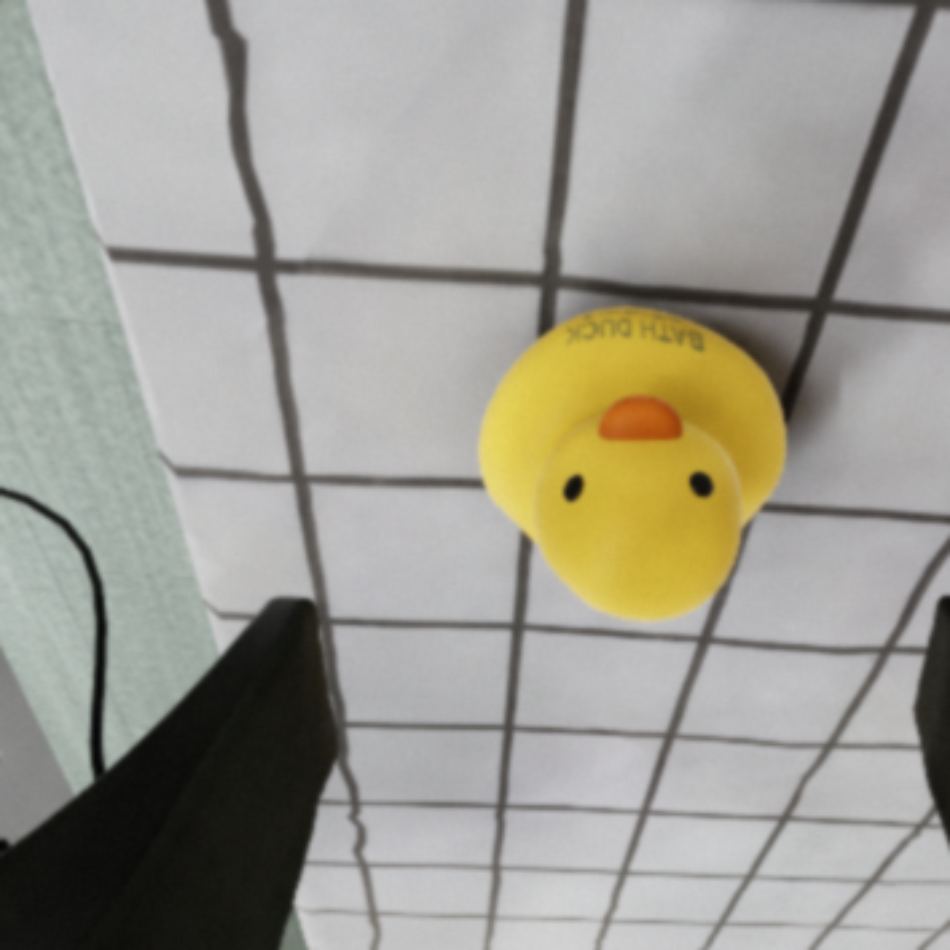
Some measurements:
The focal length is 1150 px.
The yellow rubber duck measures 4.1 cm across.
The camera sees the yellow rubber duck at a depth of 14.4 cm.
